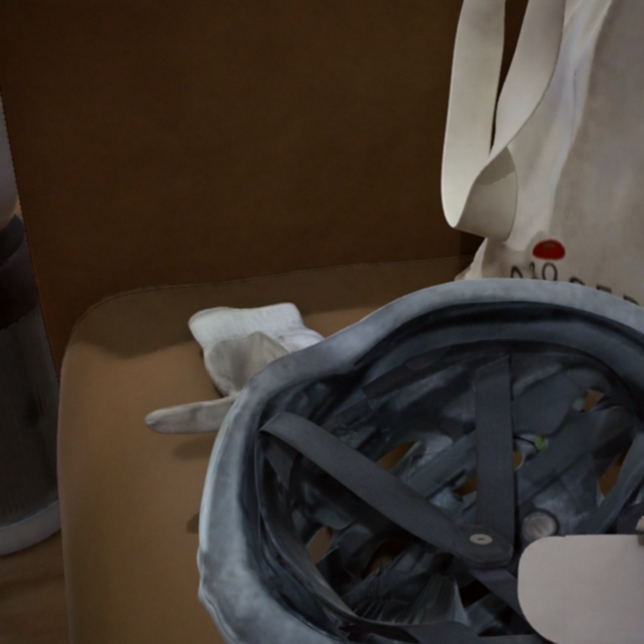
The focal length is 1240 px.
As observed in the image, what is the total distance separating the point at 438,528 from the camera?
505 mm

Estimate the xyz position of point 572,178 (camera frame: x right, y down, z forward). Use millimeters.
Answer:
(131, -75, 651)

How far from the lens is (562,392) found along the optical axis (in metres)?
0.597

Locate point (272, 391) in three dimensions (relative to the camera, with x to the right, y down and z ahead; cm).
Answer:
(-2.2, 3.0, 54.8)

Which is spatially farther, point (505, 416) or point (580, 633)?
point (505, 416)

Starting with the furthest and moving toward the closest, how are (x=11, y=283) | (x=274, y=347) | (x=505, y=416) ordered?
1. (x=11, y=283)
2. (x=274, y=347)
3. (x=505, y=416)

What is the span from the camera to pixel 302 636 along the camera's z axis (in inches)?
18.83

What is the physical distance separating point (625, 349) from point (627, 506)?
0.072 meters

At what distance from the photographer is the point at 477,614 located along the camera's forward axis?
570 mm

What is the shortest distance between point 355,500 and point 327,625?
12.4 centimetres

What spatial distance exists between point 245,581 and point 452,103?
0.369m

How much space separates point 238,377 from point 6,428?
1.807 feet

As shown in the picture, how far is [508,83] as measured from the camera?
0.648 m

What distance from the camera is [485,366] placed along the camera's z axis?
0.591 meters

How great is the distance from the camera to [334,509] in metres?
0.595

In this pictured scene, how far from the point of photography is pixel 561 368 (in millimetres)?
598

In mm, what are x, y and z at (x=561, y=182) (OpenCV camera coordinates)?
(127, -74, 659)

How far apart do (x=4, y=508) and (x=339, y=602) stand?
2.800 ft

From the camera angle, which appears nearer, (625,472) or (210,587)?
(210,587)

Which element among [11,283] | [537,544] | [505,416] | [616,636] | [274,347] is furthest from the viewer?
[11,283]

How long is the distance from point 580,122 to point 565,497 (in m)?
0.193

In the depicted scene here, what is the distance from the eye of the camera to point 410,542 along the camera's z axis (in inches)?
23.85
